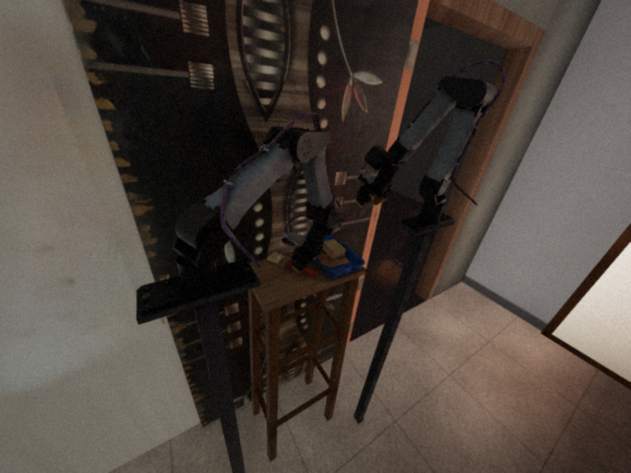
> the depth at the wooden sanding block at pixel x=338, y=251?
95.8 centimeters
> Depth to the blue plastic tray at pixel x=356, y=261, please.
95.4 centimeters
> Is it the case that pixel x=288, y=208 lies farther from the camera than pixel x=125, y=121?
yes
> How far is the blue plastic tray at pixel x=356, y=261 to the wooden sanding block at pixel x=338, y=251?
8.1 centimeters
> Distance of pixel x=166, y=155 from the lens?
70.2 centimeters
